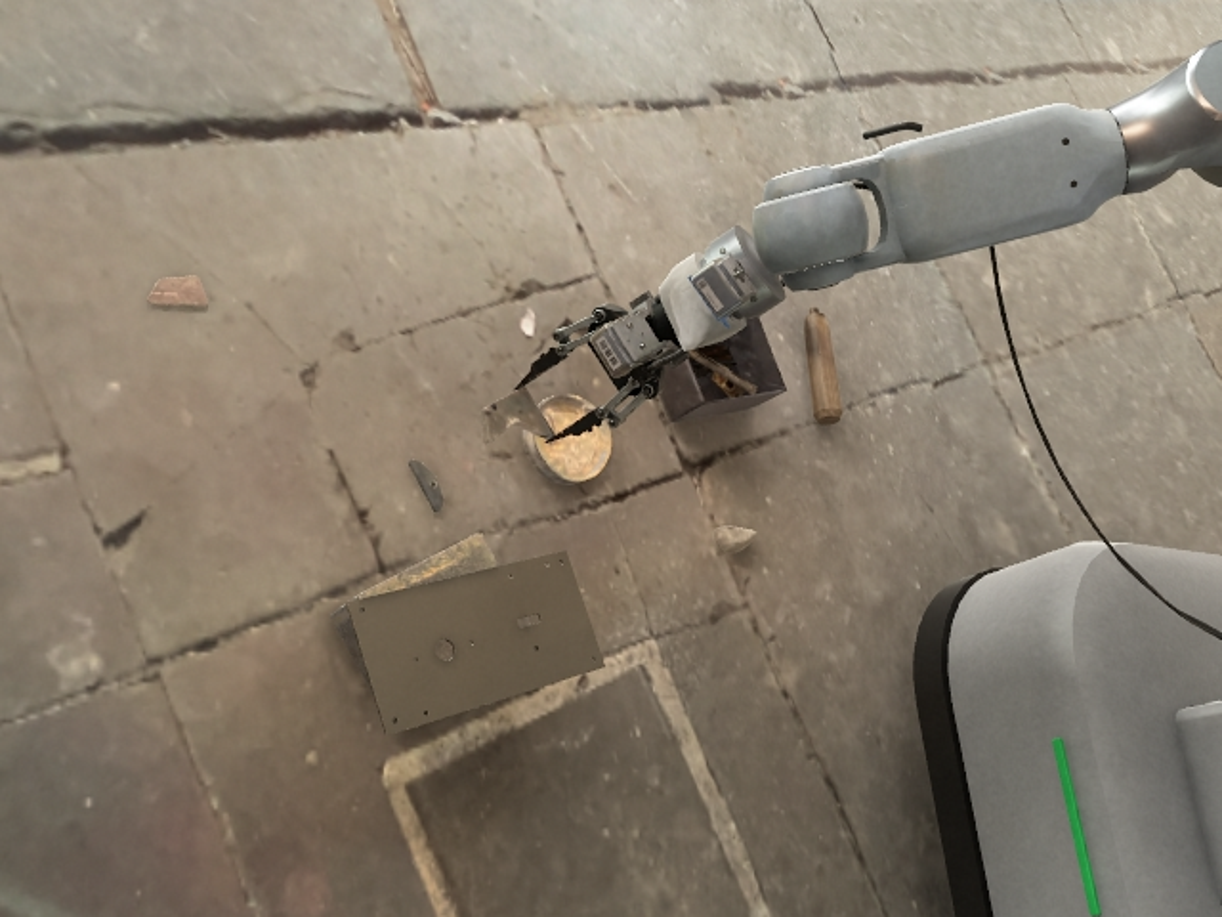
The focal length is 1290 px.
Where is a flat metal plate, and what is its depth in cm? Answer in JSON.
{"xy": [556, 591], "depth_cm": 113.9}
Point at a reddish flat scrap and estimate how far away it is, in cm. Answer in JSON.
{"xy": [159, 295], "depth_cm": 108.8}
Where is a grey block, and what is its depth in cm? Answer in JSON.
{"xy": [474, 545], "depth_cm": 111.0}
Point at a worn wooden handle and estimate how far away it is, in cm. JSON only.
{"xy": [821, 362], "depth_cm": 151.2}
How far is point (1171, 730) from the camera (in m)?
1.242
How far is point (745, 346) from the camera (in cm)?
144.4
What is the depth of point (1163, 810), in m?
1.199
